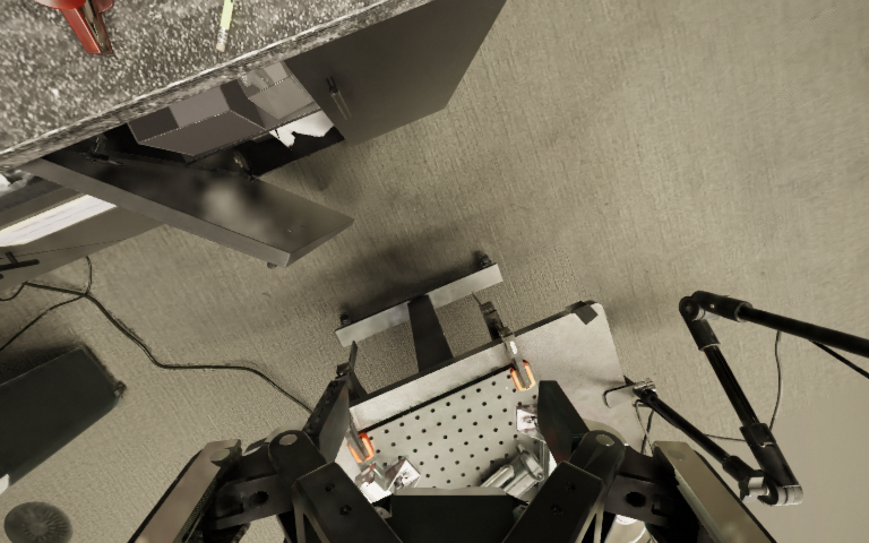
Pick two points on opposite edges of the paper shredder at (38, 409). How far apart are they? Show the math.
Physical size ~ 23.2 cm
Opposite edges: (14, 377), (65, 445)
Size in the image = sqrt((65 - 14)**2 + (445 - 377)**2) = 85 px
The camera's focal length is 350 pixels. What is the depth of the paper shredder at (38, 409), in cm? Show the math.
Depth = focal length * physical size / size in the image = 350 * 23.2 / 85 = 95.5 cm
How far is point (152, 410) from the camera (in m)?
1.27
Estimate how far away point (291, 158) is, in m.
1.05
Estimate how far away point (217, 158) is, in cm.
83.6
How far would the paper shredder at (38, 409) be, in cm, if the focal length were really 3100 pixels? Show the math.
Depth = focal length * physical size / size in the image = 3100 * 23.2 / 85 = 846.1 cm
